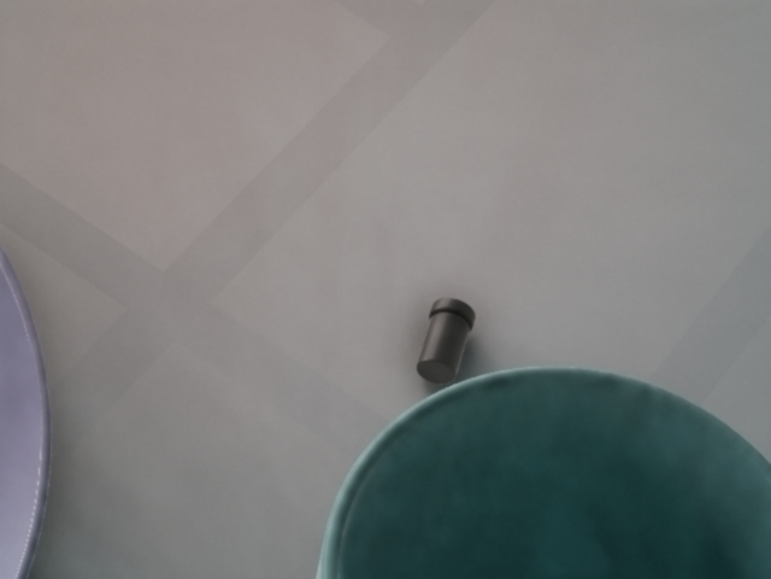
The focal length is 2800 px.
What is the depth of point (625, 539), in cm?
46.8
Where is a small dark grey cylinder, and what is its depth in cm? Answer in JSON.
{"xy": [453, 315], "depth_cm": 54.6}
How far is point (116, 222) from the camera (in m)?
0.558
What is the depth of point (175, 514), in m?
0.523
